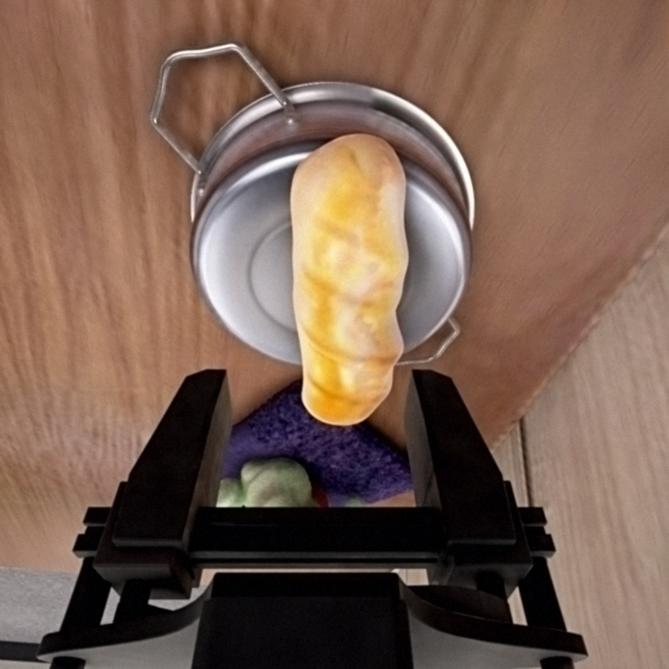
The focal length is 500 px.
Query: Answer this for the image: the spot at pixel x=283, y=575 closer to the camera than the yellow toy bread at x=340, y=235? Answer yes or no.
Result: Yes
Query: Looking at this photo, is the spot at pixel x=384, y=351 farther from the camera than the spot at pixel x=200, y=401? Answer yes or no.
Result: Yes
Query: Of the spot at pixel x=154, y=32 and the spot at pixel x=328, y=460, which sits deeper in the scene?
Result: The spot at pixel x=328, y=460
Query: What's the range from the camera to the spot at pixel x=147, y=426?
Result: 269 mm
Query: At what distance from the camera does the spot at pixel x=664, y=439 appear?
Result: 170 mm
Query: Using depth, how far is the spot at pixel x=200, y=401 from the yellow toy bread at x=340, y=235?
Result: 52 mm
